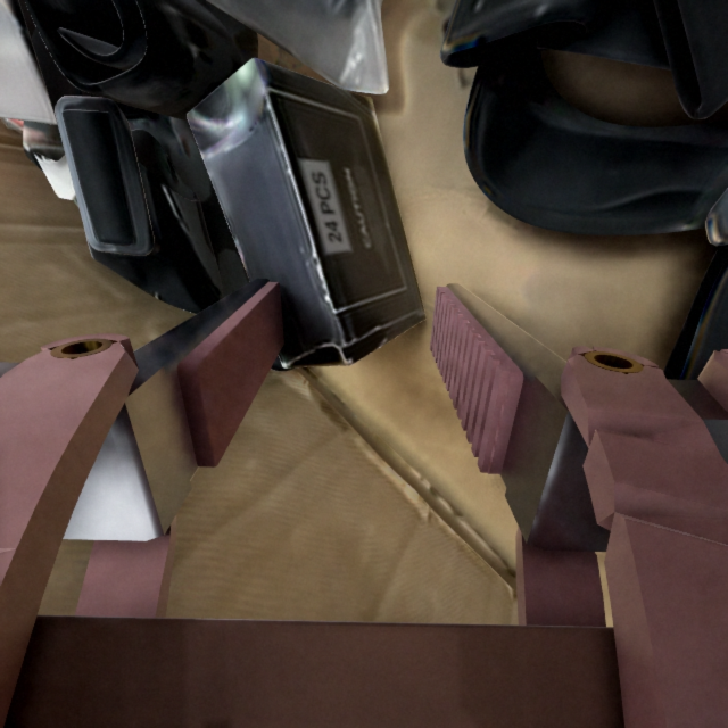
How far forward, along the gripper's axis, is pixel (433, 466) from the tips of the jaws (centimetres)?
about 1.8 cm

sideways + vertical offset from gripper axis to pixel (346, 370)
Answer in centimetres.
0.6 cm to the left / 4.0 cm down

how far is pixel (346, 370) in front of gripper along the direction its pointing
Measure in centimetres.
about 4.3 cm

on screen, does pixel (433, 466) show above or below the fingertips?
below

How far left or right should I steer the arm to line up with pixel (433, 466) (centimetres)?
3.2 cm to the right

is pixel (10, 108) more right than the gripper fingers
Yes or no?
no

